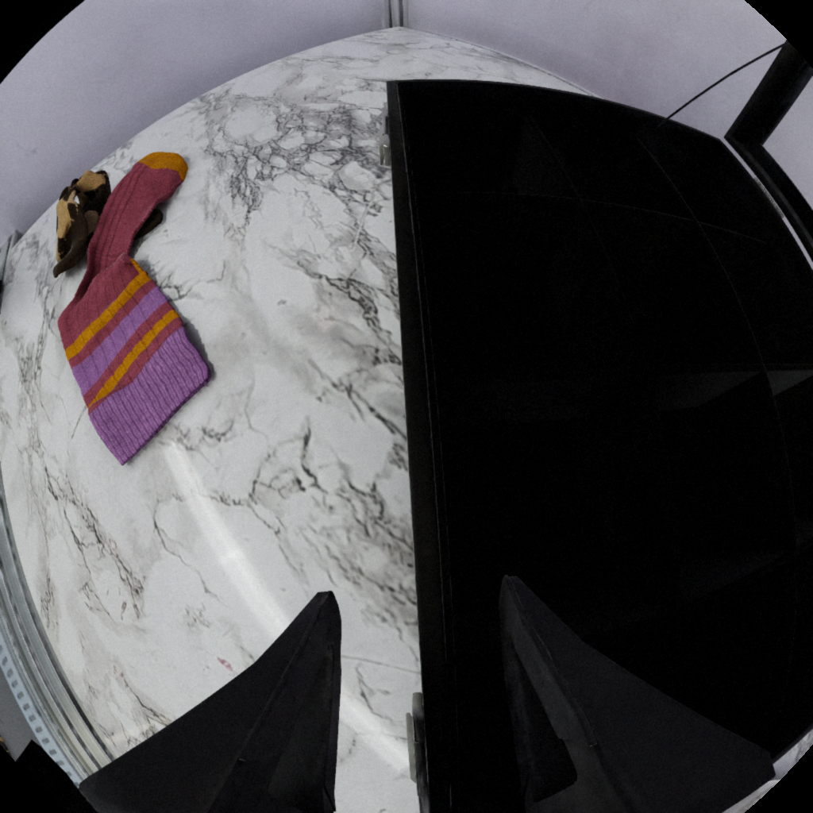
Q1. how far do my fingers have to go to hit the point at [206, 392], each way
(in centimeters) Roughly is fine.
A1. 11 cm left / 3 cm up / 10 cm forward

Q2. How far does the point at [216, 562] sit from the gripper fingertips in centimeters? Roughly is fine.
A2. 11 cm

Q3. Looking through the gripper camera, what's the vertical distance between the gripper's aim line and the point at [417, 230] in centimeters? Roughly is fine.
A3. 10 cm up

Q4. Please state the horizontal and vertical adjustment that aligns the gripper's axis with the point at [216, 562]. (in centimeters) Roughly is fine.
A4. 9 cm left / 4 cm down

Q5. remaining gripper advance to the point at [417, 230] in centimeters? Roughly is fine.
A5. 5 cm

